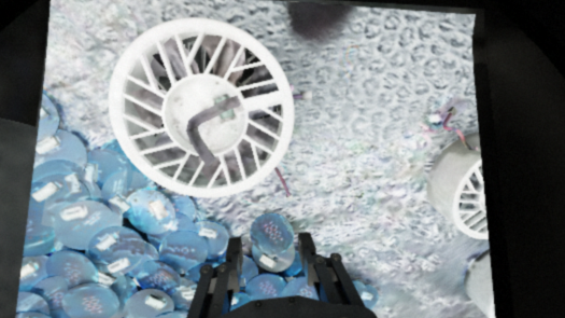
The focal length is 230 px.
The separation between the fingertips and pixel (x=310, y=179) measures 5 cm.
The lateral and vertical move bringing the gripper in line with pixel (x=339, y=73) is 5 cm to the right and 12 cm up.
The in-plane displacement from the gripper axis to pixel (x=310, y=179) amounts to 3 cm to the right and 4 cm up.
